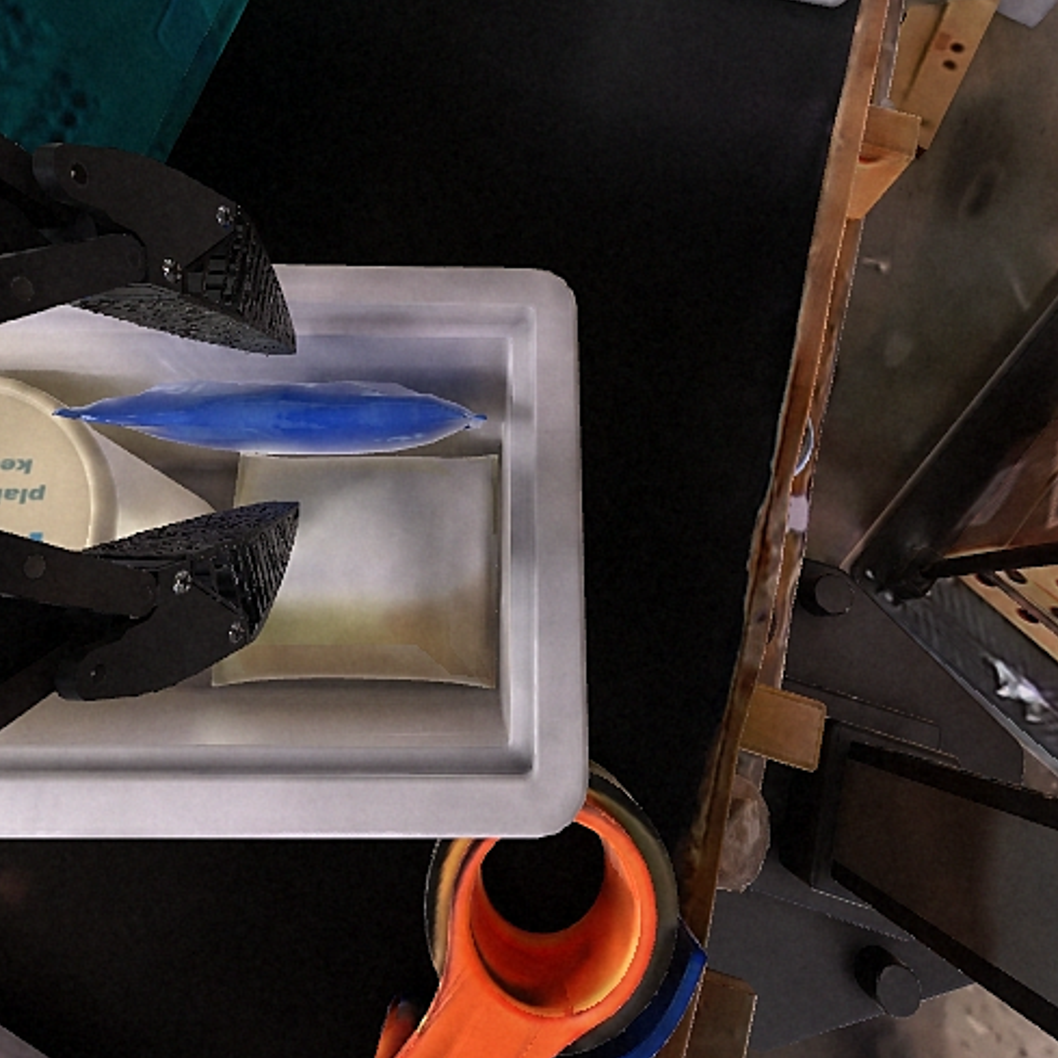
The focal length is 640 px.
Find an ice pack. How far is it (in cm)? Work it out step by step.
Location: (310, 431)
Opposite edges: (61, 416), (486, 416)
Span in pixels = 486 − 61 = 425 px
True span ≈ 11.5 cm
Depth = focal length × true span / span in pixels = 640 × 11.5 / 425 = 17.3 cm
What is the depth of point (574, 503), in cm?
17.9
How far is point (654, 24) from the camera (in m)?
0.453
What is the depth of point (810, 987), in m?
0.753
